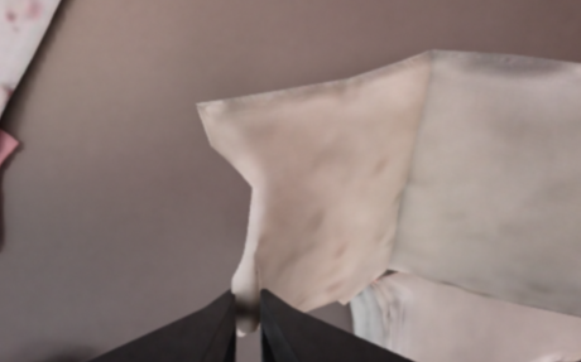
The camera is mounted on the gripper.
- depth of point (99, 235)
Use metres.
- About 0.209 m
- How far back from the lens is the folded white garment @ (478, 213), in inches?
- About 7.4 in
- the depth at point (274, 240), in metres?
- About 0.111 m
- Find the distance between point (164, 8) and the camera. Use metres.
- About 0.177 m
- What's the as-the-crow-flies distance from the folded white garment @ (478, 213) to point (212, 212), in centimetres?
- About 18.4 cm
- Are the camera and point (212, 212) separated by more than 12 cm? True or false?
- True
